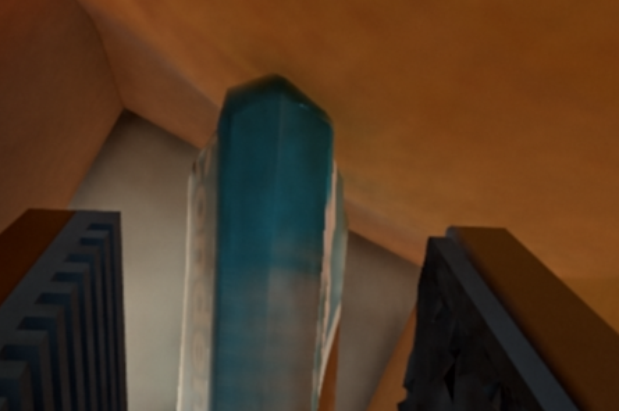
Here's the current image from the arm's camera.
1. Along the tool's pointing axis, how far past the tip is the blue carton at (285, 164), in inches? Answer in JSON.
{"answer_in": 1.2}
